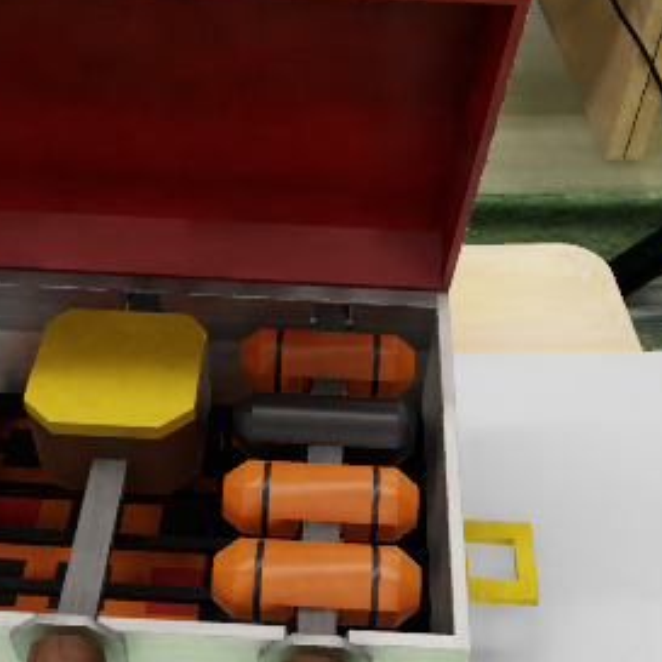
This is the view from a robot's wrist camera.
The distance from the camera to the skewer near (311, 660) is 242 mm.
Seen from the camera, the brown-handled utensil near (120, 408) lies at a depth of 287 mm.
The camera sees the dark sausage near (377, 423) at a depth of 299 mm.
